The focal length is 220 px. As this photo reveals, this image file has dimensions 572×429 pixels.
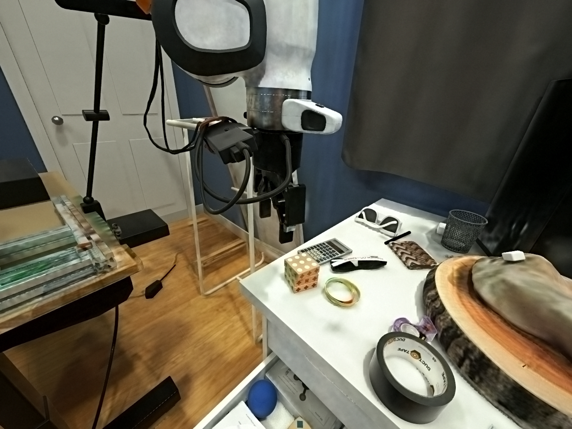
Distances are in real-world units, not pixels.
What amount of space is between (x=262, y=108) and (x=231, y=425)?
577 mm

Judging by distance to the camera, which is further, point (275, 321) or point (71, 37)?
point (71, 37)

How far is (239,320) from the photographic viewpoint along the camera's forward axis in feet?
4.154

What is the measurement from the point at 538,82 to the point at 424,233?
1.471ft

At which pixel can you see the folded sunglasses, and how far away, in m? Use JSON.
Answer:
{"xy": [344, 263], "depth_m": 0.565}

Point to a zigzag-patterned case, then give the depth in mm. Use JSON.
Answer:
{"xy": [421, 258], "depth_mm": 579}

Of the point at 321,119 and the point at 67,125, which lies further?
the point at 67,125

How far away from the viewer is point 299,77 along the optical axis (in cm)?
26.5

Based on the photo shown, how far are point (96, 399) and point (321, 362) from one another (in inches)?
44.04

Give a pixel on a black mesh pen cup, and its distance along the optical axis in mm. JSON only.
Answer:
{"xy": [449, 245], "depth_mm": 658}

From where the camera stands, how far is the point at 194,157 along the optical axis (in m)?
0.263

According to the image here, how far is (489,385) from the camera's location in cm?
31.0

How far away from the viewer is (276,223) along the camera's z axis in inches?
53.23

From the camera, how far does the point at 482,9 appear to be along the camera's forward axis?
21.93 inches

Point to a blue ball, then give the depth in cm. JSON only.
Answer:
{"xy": [266, 395], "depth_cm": 46.9}

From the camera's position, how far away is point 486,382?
1.022 feet

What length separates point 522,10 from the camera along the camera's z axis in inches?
20.59

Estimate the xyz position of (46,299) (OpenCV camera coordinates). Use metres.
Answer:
(-0.481, 0.170, 0.449)

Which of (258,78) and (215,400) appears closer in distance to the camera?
(258,78)

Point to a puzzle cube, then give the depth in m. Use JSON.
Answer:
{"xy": [307, 269], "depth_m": 0.462}

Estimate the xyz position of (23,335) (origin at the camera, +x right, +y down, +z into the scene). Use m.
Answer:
(-0.535, 0.248, 0.458)

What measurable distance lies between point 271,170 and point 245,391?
1.610 ft
